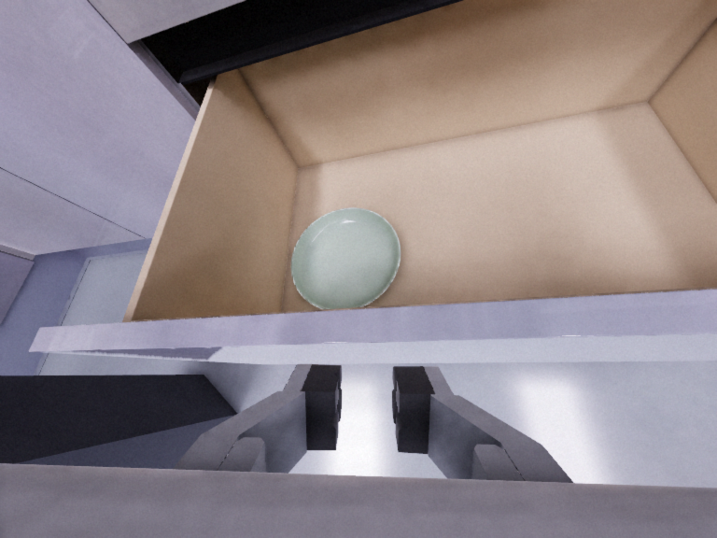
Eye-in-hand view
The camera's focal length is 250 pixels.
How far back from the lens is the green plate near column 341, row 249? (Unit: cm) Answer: 46.6
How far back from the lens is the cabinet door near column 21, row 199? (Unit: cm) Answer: 50.7
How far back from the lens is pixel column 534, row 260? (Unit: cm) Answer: 38.3
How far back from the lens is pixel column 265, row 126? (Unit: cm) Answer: 45.7
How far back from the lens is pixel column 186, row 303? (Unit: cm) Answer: 26.7
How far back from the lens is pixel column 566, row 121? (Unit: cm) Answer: 46.2
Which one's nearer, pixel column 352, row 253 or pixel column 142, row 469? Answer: pixel column 142, row 469
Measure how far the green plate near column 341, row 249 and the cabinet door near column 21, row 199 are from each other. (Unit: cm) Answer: 66.7
